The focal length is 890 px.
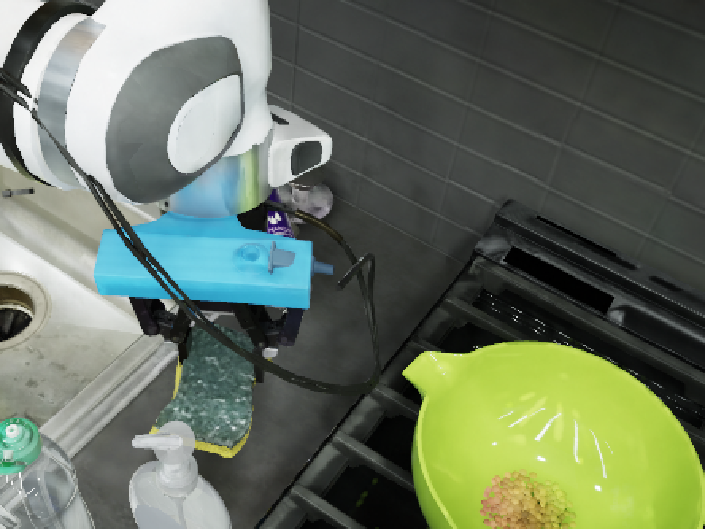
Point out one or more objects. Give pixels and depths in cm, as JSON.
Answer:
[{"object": "green colander bowl", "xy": [629, 445], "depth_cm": 64.7}, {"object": "clear soap pump bottle", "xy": [164, 518], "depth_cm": 63.1}, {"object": "lentils", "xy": [518, 521], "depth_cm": 63.0}]

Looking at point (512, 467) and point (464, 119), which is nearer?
point (512, 467)

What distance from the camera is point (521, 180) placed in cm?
85.2

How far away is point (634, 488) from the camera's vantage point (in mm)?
638

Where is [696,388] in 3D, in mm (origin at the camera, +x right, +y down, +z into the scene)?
(286, 103, 754)

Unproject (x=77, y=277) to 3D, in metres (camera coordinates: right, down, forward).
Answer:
(-0.330, 0.015, 1.048)

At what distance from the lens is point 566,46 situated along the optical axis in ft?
2.447

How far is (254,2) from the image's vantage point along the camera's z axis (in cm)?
51.4

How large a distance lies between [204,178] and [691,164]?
1.365 ft

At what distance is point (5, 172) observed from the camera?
106.5cm

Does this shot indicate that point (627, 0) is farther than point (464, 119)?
No

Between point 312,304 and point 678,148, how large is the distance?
1.212 ft

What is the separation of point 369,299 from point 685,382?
0.956ft

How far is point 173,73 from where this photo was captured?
1.477 ft

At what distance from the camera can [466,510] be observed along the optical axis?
630 millimetres

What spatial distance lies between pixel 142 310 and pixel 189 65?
0.261 meters

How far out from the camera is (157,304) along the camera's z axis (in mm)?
693

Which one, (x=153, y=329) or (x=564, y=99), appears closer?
(x=153, y=329)
